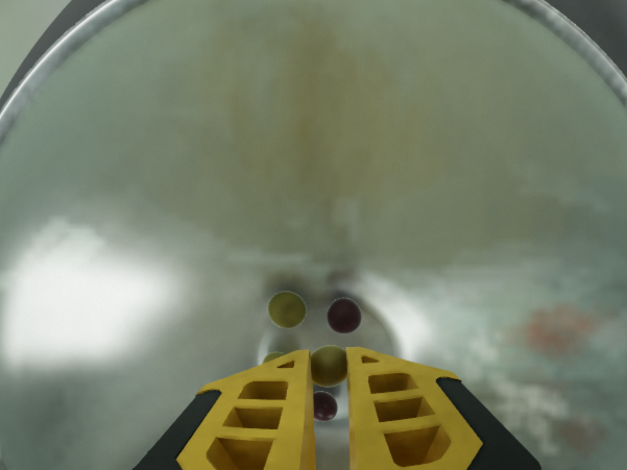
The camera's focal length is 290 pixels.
Prompt: I need to know: is the spot at pixel (526, 334) over 20 centimeters from the camera? Return a boolean.
Response: false

Prompt: Distance, the spot at pixel (415, 338) to the spot at pixel (526, 334)?
Response: 4.7 centimeters

Prompt: Pick the nearer of the spot at pixel (52, 272) and the spot at pixel (460, 295).
Response: the spot at pixel (52, 272)

